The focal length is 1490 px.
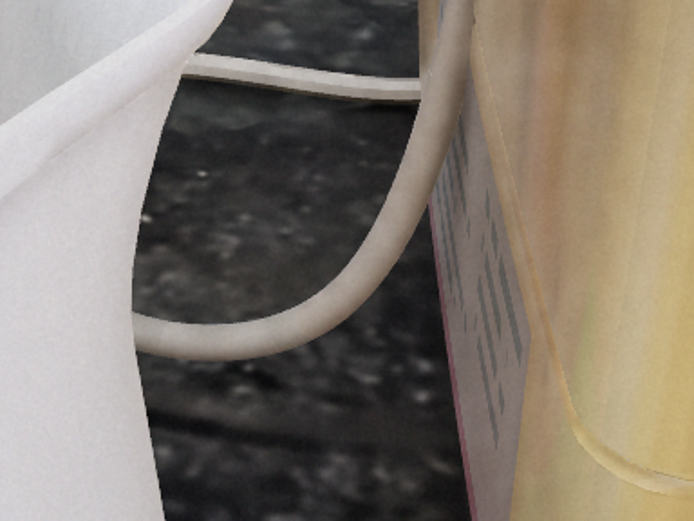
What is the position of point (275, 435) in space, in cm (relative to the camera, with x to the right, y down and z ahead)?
(-1.9, 4.7, 40.2)

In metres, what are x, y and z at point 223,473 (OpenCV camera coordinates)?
(-0.032, 0.056, 0.390)

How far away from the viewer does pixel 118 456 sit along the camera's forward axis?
0.177 metres

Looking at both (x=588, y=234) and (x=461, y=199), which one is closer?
(x=588, y=234)

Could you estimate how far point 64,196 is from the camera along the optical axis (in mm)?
147

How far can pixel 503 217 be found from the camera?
28.5cm

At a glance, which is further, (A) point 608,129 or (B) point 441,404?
(B) point 441,404

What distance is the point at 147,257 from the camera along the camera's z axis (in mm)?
466

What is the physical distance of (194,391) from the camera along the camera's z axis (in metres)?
0.416

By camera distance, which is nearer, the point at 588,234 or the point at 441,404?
the point at 588,234

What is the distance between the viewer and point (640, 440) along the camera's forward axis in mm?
212

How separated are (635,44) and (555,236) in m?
0.055

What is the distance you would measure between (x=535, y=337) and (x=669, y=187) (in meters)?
0.070

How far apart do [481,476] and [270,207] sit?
190mm

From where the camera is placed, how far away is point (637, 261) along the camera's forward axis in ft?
0.649

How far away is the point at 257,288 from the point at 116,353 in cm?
28.3

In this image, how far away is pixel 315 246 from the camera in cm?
47.2

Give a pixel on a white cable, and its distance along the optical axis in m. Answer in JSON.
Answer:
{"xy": [438, 116], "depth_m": 0.343}
